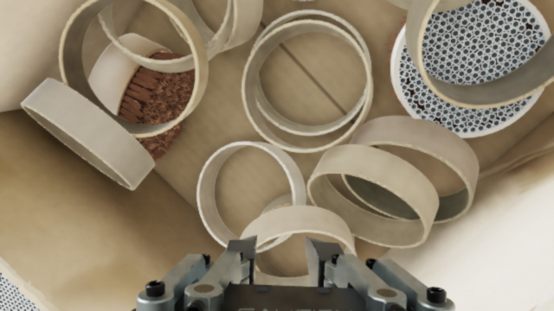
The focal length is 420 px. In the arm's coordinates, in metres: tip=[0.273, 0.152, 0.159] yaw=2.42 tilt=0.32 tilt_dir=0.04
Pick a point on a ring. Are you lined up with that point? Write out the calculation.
Ring: at (530, 84)
Where the gripper would land: (314, 166)
Gap right in the image ≈ 0.127 m
Gap up in the image ≈ 0.087 m
Image right, in the arm's axes = (cos(yaw), sin(yaw)) = (cos(2.42), sin(2.42)) = (-0.751, 0.661)
Image up, in the arm's axes = (-sin(yaw), cos(yaw)) = (-0.661, -0.751)
Move = gap right × image right + gap up × image up = 0.127 × (-0.751, 0.661) + 0.087 × (-0.661, -0.751) = (-0.153, 0.019) m
New position = tip + move = (0.273, 0.152) + (-0.153, 0.019) = (0.120, 0.171) m
Distance to move = √((-0.153)² + 0.019²) = 0.154 m
Lined up (within 0.02 m)? 0.154 ≥ 0.02, so no
